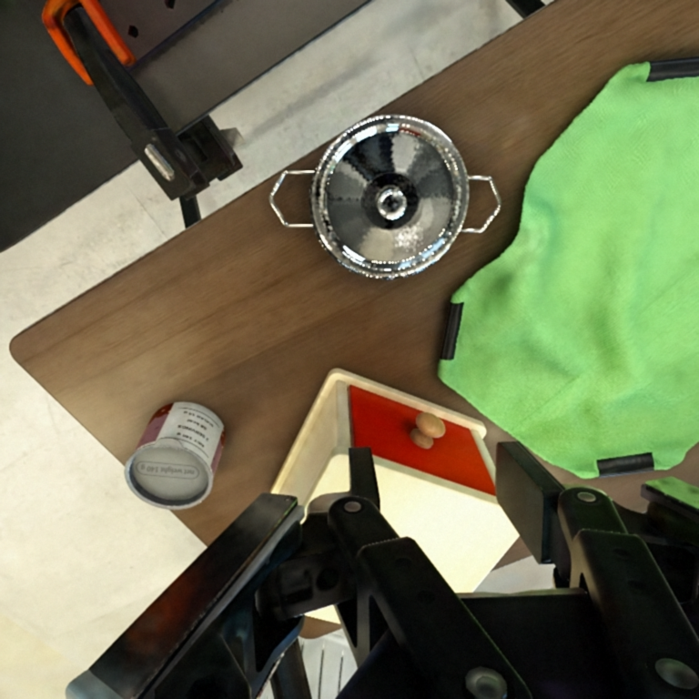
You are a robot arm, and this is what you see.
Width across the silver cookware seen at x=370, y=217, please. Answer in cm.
9.7 centimeters.

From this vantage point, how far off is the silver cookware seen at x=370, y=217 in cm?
30.8 centimeters.

